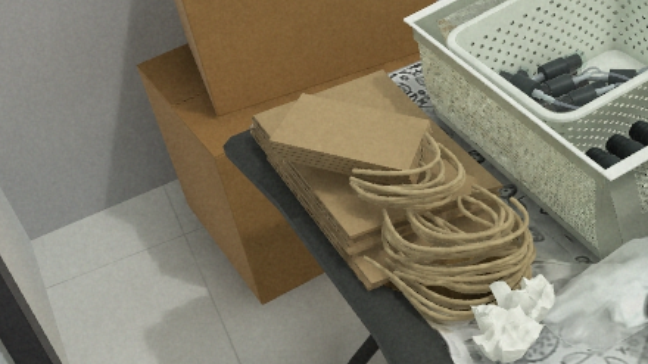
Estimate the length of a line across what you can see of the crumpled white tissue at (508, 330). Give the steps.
Physical span ≈ 3.6 cm
Endpoints: (508, 310), (508, 362)
Span in pixels = 362 - 310 = 52 px
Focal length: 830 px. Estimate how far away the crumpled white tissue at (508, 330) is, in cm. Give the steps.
Distance = focal length × physical span / span in pixels = 830 × 3.6 / 52 = 57.5 cm
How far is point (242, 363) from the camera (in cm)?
116.0
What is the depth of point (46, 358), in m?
0.794
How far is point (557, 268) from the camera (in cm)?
66.5
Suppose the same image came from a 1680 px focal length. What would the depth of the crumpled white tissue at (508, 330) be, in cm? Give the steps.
Distance = focal length × physical span / span in pixels = 1680 × 3.6 / 52 = 116.3 cm
